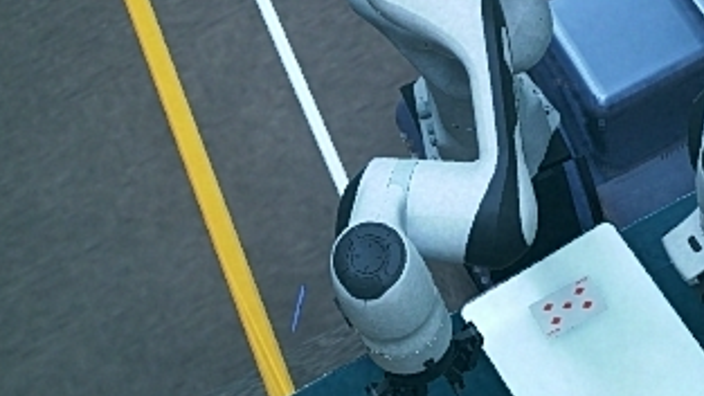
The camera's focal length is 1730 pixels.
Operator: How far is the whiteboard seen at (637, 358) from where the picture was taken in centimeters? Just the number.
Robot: 209
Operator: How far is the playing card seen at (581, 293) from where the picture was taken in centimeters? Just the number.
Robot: 215
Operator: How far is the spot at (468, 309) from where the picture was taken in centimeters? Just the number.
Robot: 218
